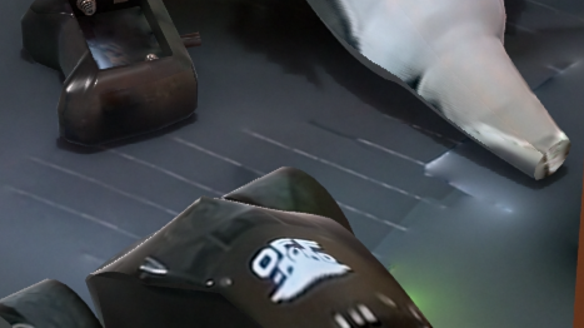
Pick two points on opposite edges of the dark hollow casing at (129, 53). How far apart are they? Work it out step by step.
Physical size ≈ 6.0 cm
Edges: (60, 71), (199, 36)
Apparent size = √((199 − 60)² + (71 − 36)²) = 143 px
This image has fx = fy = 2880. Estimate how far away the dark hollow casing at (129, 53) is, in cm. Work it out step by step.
Distance = focal length × physical size ÷ apparent size = 2880 × 6.0 ÷ 143 = 120.8 cm
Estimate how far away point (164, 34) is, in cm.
118.2
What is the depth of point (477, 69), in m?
1.147
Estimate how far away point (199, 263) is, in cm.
96.2
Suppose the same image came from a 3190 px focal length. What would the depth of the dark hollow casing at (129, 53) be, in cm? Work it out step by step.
Distance = focal length × physical size ÷ apparent size = 3190 × 6.0 ÷ 143 = 133.8 cm
